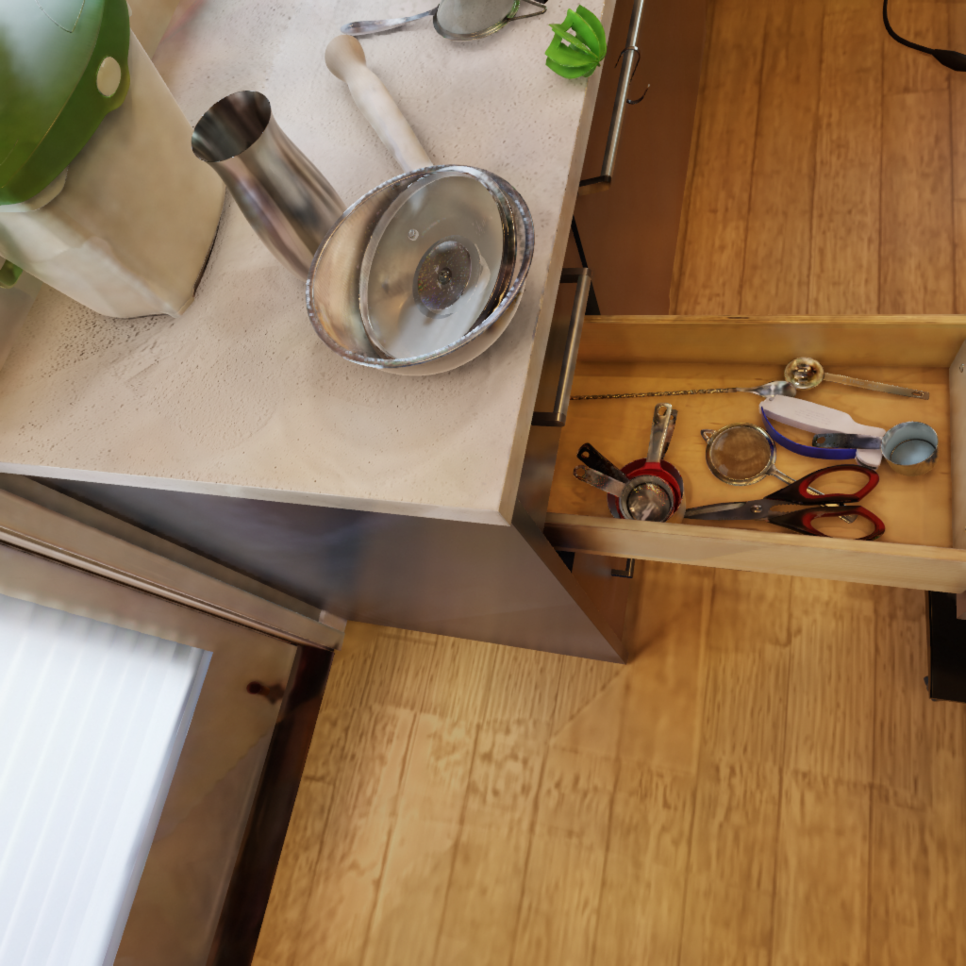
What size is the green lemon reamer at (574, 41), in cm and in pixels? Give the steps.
Actual span ≈ 5.2 cm
Edges: (550, 41), (605, 41)
Span in pixels = 605 - 550 = 55 px
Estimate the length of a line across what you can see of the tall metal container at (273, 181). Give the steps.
Actual span ≈ 7.5 cm
Edges: (239, 208), (307, 156)
Span in pixels = sqrt((307 - 239)^2 + (208 - 156)^2) = 86 px
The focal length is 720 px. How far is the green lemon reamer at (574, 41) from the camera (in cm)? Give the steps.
Distance from the camera = focal length * actual span / span in pixels = 720 * 5.2 / 55 = 68.1 cm
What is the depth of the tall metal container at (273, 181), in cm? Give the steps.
Distance from the camera = focal length * actual span / span in pixels = 720 * 7.5 / 86 = 62.8 cm
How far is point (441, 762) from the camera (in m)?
1.412
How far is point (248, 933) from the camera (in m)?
1.391
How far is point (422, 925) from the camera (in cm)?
131.2
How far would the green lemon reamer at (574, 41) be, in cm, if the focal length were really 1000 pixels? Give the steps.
Distance from the camera = focal length * actual span / span in pixels = 1000 * 5.2 / 55 = 94.5 cm
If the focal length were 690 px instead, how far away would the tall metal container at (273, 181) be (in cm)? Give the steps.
Distance from the camera = focal length * actual span / span in pixels = 690 * 7.5 / 86 = 60.2 cm
